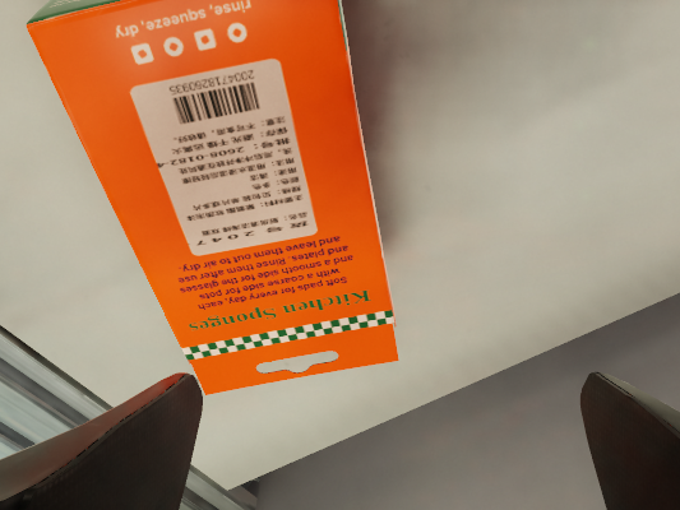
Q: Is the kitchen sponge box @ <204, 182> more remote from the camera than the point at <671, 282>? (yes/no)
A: no
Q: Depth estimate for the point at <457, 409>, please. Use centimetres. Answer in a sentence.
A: Along the camera's viewing axis, the point at <457, 409> is 32.9 cm out.
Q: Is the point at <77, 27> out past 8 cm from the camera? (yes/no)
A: yes
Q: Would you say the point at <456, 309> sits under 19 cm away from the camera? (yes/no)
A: no
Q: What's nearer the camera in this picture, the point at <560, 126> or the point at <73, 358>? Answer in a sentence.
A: Of the point at <560, 126> and the point at <73, 358>, the camera is closer to the point at <560, 126>.
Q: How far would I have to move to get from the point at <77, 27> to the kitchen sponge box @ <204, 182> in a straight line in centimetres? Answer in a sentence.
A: The 3D distance between the point at <77, 27> and the kitchen sponge box @ <204, 182> comes to 4.7 cm.
